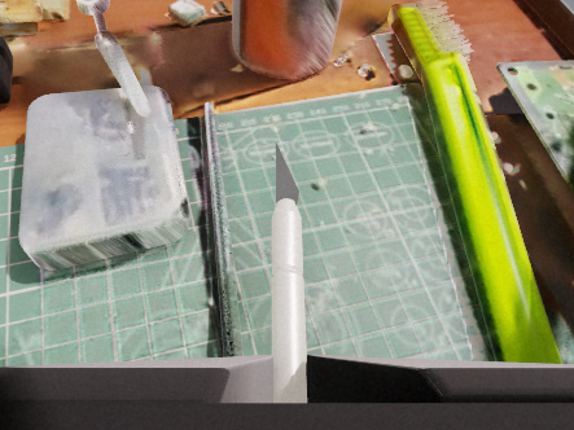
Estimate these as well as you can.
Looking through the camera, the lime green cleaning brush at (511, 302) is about 142 millimeters away.
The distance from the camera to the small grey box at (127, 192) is 152 millimeters.
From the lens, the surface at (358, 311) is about 152 millimeters away.
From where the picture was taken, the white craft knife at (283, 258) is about 119 millimeters away.
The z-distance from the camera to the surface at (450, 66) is 188 millimeters.
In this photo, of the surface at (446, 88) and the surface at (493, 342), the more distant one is the surface at (446, 88).
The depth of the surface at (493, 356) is 149 millimeters.
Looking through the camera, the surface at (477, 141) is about 169 millimeters away.
